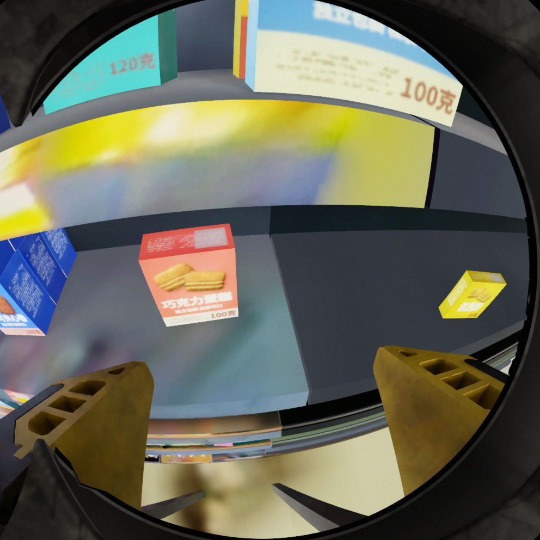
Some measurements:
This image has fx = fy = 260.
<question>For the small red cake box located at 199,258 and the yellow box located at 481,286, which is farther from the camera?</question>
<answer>The yellow box</answer>
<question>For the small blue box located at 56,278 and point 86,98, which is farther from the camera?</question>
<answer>The small blue box located at 56,278</answer>
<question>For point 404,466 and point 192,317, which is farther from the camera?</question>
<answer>Point 192,317</answer>
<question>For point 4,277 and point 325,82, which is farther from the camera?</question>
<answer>Point 4,277</answer>
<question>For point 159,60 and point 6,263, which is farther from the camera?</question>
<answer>Point 6,263</answer>
